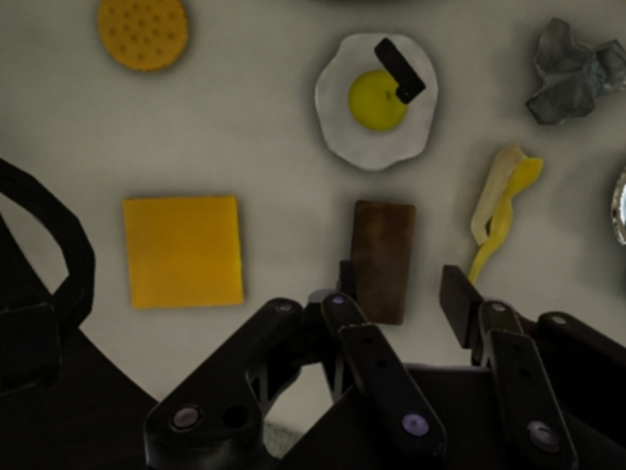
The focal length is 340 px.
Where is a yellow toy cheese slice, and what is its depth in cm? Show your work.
Position in the image: (192, 246)
Edge pixels: (128, 254), (240, 248)
Size in pixels = √((240 − 128)² + (254 − 248)²) = 112 px
True size ≈ 6.5 cm
Depth = focal length × true size / size in pixels = 340 × 6.5 / 112 = 19.7 cm
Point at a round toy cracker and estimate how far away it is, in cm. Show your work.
Position in the image: (151, 20)
Edge pixels: (98, 23), (189, 23)
Size in pixels = 189 − 98 = 91 px
True size ≈ 4.7 cm
Depth = focal length × true size / size in pixels = 340 × 4.7 / 91 = 17.6 cm
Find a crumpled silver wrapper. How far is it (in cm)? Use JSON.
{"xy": [573, 72], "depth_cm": 15.8}
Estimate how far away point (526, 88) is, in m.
0.180
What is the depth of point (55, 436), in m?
1.017
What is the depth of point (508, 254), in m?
0.191
